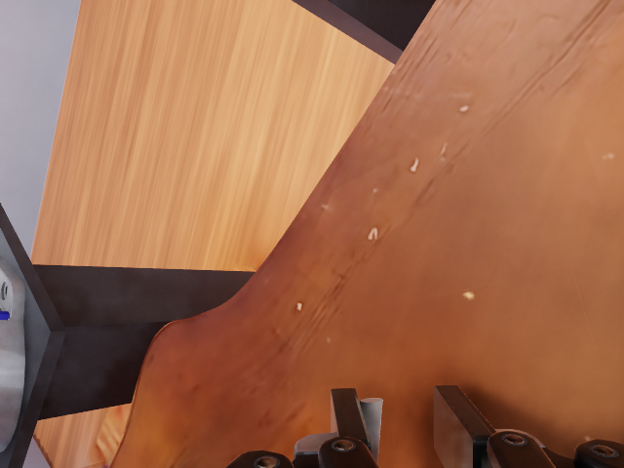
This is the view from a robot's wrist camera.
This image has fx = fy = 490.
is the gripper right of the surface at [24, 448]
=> yes
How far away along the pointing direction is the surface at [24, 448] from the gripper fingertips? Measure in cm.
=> 24.9
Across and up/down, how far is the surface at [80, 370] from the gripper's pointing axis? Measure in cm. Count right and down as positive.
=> [-25.1, 9.9]
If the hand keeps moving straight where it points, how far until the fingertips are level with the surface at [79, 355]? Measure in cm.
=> 31.8
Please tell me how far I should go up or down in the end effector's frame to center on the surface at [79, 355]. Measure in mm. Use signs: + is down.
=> 80
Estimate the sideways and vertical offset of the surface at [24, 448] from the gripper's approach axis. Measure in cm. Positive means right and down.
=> [-26.5, 13.8]
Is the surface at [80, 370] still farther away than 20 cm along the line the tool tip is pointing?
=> yes
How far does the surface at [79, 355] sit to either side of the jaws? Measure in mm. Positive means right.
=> -248
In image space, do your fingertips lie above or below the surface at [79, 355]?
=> below
